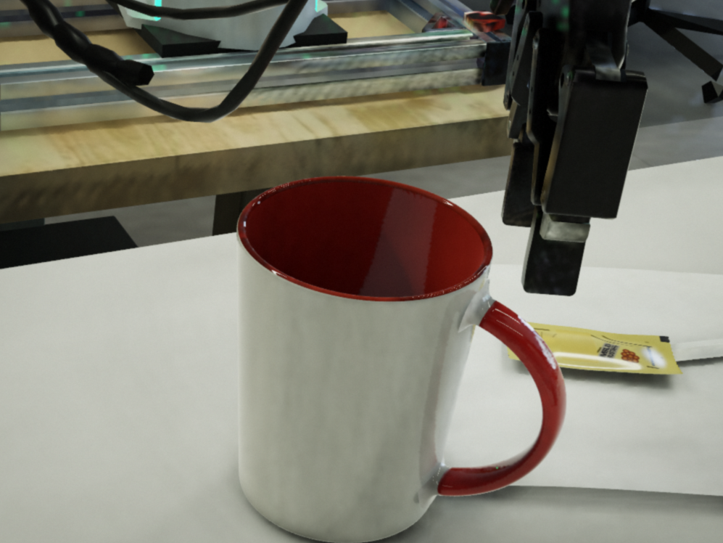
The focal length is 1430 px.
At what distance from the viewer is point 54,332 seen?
0.624m

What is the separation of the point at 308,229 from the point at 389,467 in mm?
96

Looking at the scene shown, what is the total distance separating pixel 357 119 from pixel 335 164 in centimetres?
4.8

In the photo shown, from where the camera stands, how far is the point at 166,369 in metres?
0.609

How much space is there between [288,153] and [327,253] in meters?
0.619

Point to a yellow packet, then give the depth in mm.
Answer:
[606, 357], 644 mm

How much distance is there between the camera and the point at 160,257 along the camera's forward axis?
0.692 m

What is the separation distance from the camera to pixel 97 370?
60.2 centimetres

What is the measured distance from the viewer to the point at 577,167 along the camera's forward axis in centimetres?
52.4

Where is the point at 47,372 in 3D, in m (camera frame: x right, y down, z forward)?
(-0.131, 0.042, 0.597)

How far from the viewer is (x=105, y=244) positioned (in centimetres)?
204.3

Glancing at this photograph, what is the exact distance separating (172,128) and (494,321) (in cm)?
70.2

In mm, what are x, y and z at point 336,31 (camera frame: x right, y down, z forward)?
(-21, -207, 1236)

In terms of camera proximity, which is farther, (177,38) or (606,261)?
(177,38)

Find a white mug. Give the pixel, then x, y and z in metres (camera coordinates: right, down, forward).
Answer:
[335,287], at (-0.010, 0.006, 0.554)

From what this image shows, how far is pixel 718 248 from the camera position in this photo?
773 millimetres

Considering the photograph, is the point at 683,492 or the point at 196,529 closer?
the point at 196,529

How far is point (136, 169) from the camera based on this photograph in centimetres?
109.6
